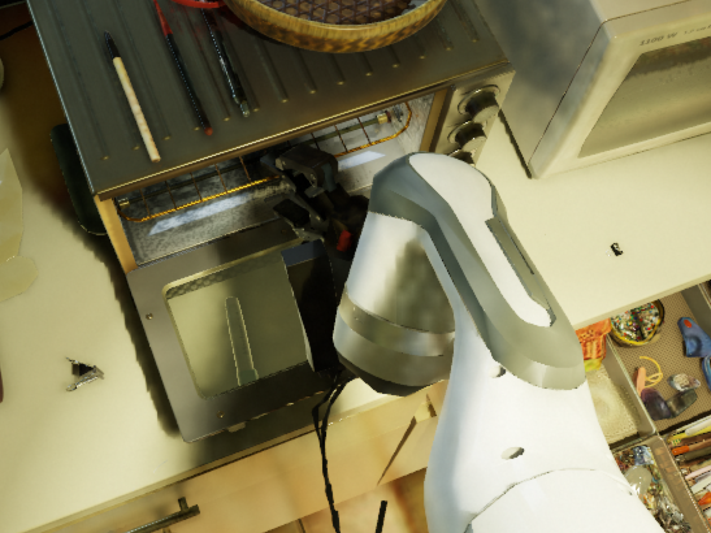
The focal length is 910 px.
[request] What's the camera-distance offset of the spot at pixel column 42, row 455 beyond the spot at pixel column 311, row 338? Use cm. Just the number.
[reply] 14.5
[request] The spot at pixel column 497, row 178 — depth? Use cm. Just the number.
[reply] 112.0
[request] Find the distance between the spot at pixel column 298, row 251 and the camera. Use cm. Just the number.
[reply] 76.2
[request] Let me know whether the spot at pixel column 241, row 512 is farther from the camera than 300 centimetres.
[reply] no
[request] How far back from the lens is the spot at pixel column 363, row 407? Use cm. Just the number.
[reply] 101.6
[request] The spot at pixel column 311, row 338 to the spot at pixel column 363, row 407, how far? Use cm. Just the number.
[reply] 22.9
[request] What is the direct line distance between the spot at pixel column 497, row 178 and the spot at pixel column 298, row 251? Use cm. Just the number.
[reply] 43.2
